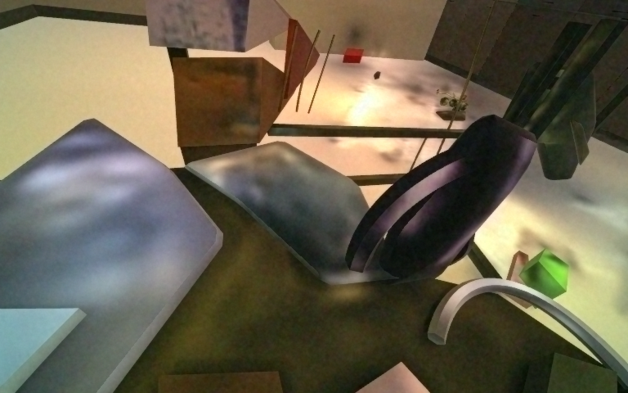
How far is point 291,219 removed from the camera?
116 mm

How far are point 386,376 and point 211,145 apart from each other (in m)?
0.33

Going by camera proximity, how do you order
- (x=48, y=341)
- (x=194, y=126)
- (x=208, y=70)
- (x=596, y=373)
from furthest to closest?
1. (x=194, y=126)
2. (x=208, y=70)
3. (x=596, y=373)
4. (x=48, y=341)

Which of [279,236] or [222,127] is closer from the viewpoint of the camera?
[279,236]

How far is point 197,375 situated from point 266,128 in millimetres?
345

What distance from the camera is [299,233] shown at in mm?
111

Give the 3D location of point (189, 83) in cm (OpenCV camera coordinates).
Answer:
(-14.4, -13.1, 27.7)

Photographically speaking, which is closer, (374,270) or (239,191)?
(374,270)

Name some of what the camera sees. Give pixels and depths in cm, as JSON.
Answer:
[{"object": "grey angular sheet", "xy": [324, 201], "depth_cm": 12.7}]

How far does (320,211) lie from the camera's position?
121mm

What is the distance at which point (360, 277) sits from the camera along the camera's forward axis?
10.1 centimetres

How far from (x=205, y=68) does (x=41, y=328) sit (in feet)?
0.92

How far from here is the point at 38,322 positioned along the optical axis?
0.205 feet

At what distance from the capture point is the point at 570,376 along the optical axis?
8.2 centimetres

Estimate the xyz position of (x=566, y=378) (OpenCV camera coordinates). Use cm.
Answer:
(8.5, 6.1, 8.1)

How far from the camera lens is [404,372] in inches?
3.00

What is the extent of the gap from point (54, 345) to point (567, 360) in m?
0.16

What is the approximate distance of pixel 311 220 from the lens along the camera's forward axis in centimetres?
11.6
